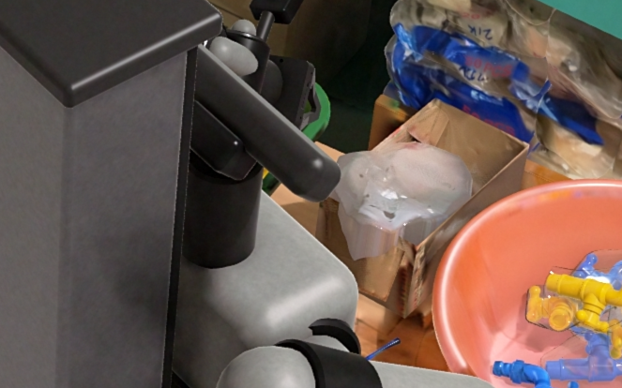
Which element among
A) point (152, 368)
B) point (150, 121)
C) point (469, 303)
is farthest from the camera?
point (469, 303)

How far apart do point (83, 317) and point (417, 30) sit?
3.380 feet

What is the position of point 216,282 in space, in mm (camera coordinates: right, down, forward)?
(-70, 65, 1944)

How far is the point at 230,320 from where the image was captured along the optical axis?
1931mm

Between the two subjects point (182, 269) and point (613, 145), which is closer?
point (182, 269)

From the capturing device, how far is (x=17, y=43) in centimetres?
166.9

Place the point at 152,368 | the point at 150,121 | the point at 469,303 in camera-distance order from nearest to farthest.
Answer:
the point at 150,121 → the point at 152,368 → the point at 469,303

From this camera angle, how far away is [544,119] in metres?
2.771

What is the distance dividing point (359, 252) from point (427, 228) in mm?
71

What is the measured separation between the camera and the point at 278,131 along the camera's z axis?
1.852 meters

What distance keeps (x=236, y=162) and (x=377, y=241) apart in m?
0.757

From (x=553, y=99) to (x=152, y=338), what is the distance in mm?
956

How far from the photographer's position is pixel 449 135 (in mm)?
2776

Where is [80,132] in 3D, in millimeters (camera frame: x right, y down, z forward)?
(-147, -39, 1681)

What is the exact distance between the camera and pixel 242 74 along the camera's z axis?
8.022ft

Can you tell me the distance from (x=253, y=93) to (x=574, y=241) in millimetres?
873

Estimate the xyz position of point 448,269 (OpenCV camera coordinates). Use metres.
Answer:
(0.134, 0.074, 2.579)

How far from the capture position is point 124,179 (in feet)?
5.731

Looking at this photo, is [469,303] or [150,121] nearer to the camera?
[150,121]

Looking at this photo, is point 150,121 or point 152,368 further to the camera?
point 152,368

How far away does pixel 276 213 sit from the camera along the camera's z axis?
1.998m

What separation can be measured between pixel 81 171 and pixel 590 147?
114.0 centimetres

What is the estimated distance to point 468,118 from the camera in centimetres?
274.7
